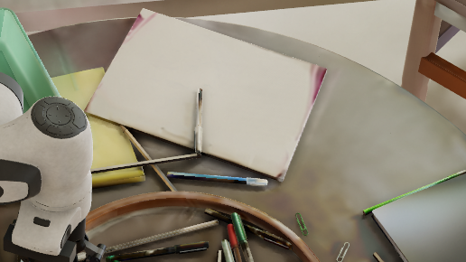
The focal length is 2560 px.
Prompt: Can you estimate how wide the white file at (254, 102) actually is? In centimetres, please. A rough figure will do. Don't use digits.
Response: Thirty-one centimetres

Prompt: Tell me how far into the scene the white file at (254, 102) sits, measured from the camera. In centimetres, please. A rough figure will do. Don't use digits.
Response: Three hundred seventy-eight centimetres

